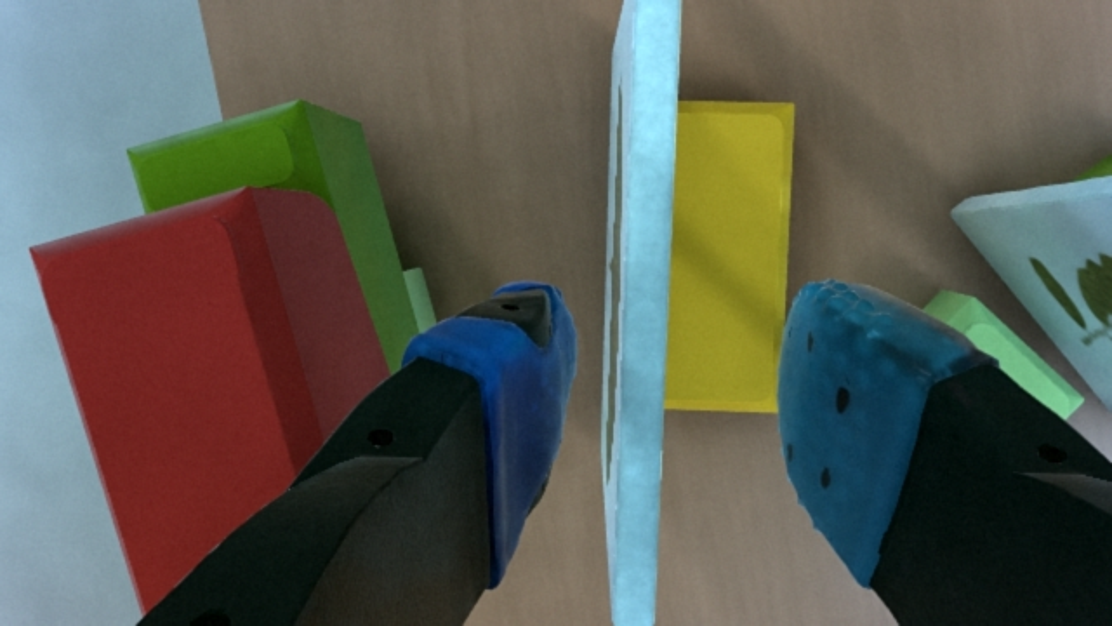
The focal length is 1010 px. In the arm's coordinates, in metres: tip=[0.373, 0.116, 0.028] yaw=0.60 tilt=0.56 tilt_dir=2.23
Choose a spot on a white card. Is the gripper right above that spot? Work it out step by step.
White card: pixel (685, 157)
Where the gripper would land: (651, 275)
Gap right in the picture ≈ 0.006 m
Gap up in the picture ≈ 0.023 m
Picture right, in the arm's axes = (cos(yaw), sin(yaw)) = (cos(0.60), sin(0.60)) = (0.825, 0.565)
Picture up, in the arm's axes = (-sin(yaw), cos(yaw)) = (-0.565, 0.825)
Move = gap right × picture right + gap up × picture up = 0.006 × (0.825, 0.565) + 0.023 × (-0.565, 0.825) = (-0.008, 0.022) m
New position = tip + move = (0.373, 0.116) + (-0.008, 0.022) = (0.365, 0.138) m
Length of the move = √((-0.008)² + 0.022²) = 0.023 m
Lined up (within 0.02 m)? 0.023 ≥ 0.02, so no
